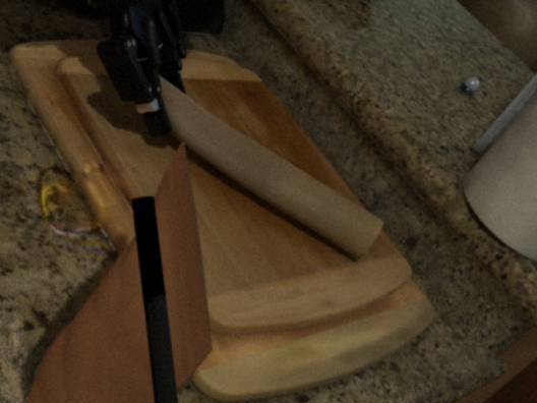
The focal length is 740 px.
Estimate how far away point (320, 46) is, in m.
0.882
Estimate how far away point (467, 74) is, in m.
1.052
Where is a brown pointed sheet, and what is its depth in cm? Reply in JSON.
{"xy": [74, 391], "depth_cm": 44.3}
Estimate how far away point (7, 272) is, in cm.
56.4
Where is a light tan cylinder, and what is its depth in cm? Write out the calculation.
Location: (258, 170)
Edges: (165, 107), (373, 242)
Size in the image = sqrt((373 - 165)^2 + (242 - 107)^2) = 248 px
Real size: about 23.3 cm
Depth = focal length * real size / size in the image = 740 * 23.3 / 248 = 69.5 cm
